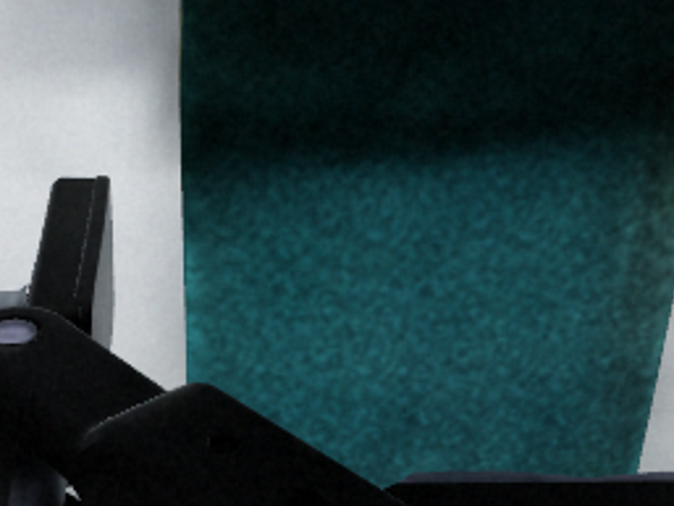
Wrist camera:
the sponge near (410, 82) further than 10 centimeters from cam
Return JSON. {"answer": true}
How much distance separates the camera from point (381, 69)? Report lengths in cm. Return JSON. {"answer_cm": 15.4}
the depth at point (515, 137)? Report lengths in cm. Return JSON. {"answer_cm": 16.1}
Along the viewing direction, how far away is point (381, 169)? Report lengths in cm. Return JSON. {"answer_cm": 16.1}
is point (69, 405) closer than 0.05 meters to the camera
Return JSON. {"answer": false}
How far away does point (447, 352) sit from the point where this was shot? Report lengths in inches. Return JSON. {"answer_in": 6.9}
